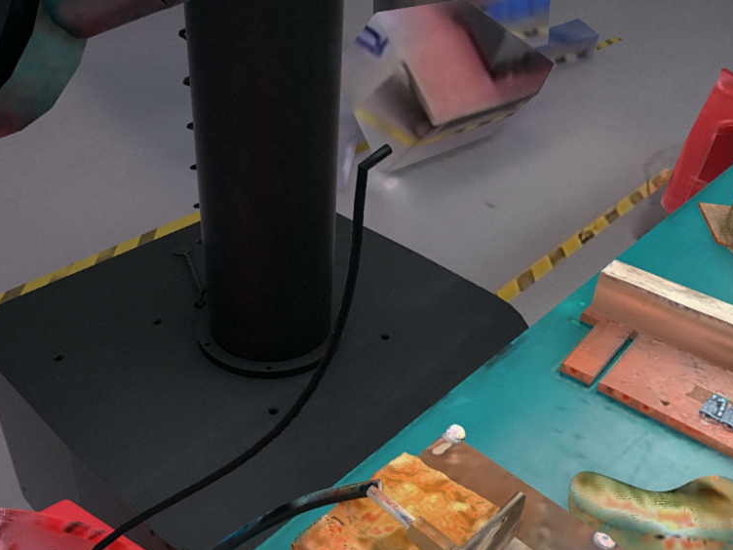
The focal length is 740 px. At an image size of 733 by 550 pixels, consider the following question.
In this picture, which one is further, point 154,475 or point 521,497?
point 154,475

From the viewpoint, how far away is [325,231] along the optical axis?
2.771 feet

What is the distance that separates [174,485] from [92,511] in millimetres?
138

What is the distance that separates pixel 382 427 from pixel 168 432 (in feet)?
0.781

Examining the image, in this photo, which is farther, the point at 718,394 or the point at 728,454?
the point at 718,394

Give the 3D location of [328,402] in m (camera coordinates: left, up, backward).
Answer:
(0.044, -0.149, -0.870)

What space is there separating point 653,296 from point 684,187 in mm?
1223

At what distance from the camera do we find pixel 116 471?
2.522 ft

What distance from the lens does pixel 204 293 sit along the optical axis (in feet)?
3.285

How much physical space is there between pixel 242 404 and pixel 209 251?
181 millimetres

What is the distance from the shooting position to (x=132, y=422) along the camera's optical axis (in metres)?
0.826

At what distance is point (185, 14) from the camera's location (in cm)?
71.7

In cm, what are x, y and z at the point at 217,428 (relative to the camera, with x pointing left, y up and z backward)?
(16.6, -17.1, -82.6)

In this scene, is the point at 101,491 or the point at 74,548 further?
the point at 101,491

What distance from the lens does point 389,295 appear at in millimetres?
1053

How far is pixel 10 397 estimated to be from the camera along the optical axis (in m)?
0.892

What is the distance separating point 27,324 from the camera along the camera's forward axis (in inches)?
37.61
